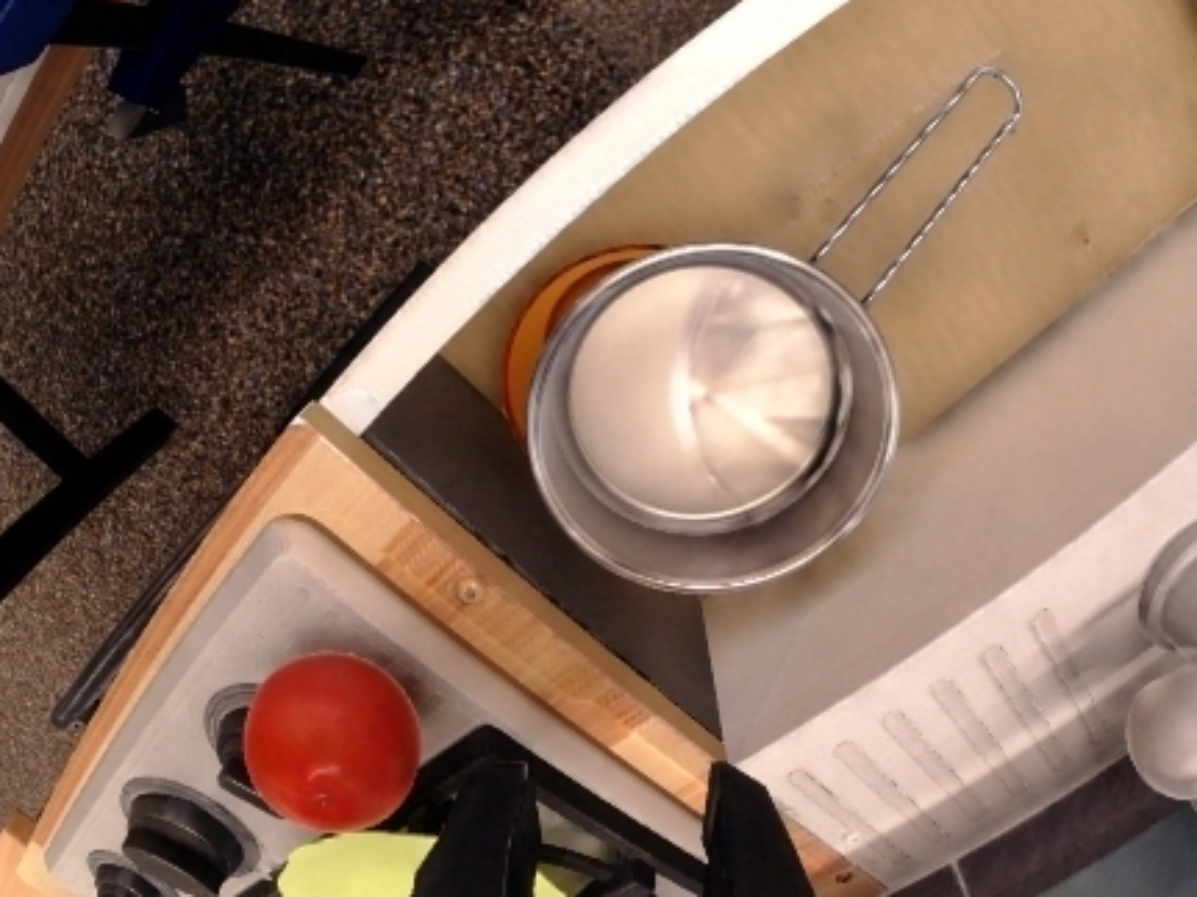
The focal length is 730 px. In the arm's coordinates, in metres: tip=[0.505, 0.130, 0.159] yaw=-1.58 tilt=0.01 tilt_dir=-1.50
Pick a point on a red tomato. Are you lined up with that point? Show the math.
Red tomato: pixel (354, 748)
Spot straight below the gripper: (616, 491)
Gap right in the image ≈ -0.058 m
Gap up in the image ≈ -0.014 m
Image right, in the arm's axes = (cos(yaw), sin(yaw)) = (cos(-1.58), sin(-1.58)) = (-0.009, -1.000)
Image up, in the arm's axes = (-sin(yaw), cos(yaw)) = (1.000, -0.009)
Move = gap right · image right + gap up · image up = -0.058 · (-0.009, -1.000) + (-0.014) · (1.000, -0.009) = (-0.013, 0.058) m
Target = tip + move = (0.505, 0.130) + (-0.013, 0.058) = (0.492, 0.188) m
Distance to move = √((-0.013)² + 0.058²) = 0.059 m
Lined up (within 0.02 m)? 0.059 ≥ 0.02, so no
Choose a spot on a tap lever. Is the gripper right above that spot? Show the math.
Tap lever: pixel (1176, 756)
Spot straight below the gripper: (616, 491)
Gap right in the image ≈ 0.148 m
Gap up in the image ≈ -0.025 m
Image right, in the arm's axes = (cos(yaw), sin(yaw)) = (cos(-1.58), sin(-1.58)) = (-0.009, -1.000)
Image up, in the arm's axes = (-sin(yaw), cos(yaw)) = (1.000, -0.009)
Move = gap right · image right + gap up · image up = 0.148 · (-0.009, -1.000) + (-0.025) · (1.000, -0.009) = (-0.026, -0.148) m
Target = tip + move = (0.505, 0.130) + (-0.026, -0.148) = (0.479, -0.018) m
Distance to move = √((-0.026)² + (-0.148)²) = 0.150 m
Lined up (within 0.02 m)? 0.150 ≥ 0.02, so no
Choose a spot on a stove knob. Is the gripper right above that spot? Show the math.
Stove knob: pixel (159, 840)
Spot straight below the gripper: (616, 491)
Gap right in the image ≈ -0.162 m
Gap up in the image ≈ -0.094 m
Image right, in the arm's axes = (cos(yaw), sin(yaw)) = (cos(-1.58), sin(-1.58)) = (-0.009, -1.000)
Image up, in the arm's axes = (-sin(yaw), cos(yaw)) = (1.000, -0.009)
Move = gap right · image right + gap up · image up = -0.162 · (-0.009, -1.000) + (-0.094) · (1.000, -0.009) = (-0.093, 0.163) m
Target = tip + move = (0.505, 0.130) + (-0.093, 0.163) = (0.412, 0.293) m
Distance to move = √((-0.093)² + 0.163²) = 0.188 m
Lined up (within 0.02 m)? 0.188 ≥ 0.02, so no
